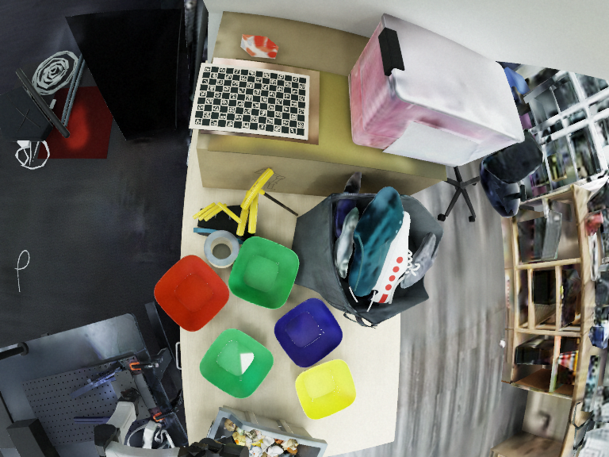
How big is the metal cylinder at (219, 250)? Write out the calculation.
Actual size ~ 10.1 cm
Endpoints: (209, 261), (234, 235)
Size in the image = sqrt((234 - 209)**2 + (261 - 235)**2) = 36 px
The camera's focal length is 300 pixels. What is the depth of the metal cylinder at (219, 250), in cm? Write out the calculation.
Distance from the camera = focal length * actual size / size in the image = 300 * 10.1 / 36 = 84.2 cm
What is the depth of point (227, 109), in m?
0.698
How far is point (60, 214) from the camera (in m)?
1.547
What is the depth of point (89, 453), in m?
0.767
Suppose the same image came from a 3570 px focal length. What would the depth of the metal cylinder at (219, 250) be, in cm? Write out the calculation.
Distance from the camera = focal length * actual size / size in the image = 3570 * 10.1 / 36 = 1001.6 cm
